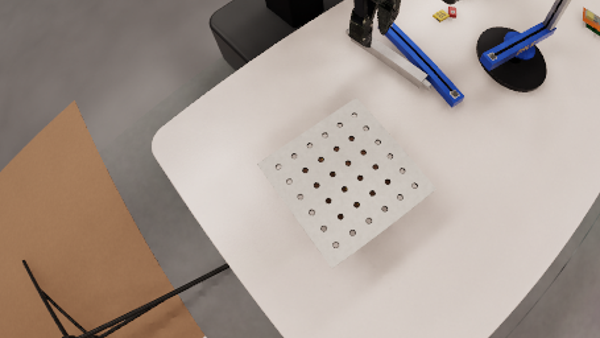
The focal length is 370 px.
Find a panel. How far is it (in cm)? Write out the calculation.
Pixel: (383, 196)
Endpoints: (294, 216), (396, 142)
Size in pixels = √((396 − 294)² + (216 − 142)²) = 126 px
Real size ≈ 16.5 cm
Depth = focal length × real size ÷ size in pixels = 370 × 16.5 ÷ 126 = 48.5 cm
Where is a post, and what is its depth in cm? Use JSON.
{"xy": [397, 60], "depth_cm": 57.4}
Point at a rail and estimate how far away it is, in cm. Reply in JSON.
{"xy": [449, 90], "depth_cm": 54.7}
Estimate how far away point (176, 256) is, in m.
1.352
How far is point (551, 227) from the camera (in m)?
0.464
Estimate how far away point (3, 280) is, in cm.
141.3
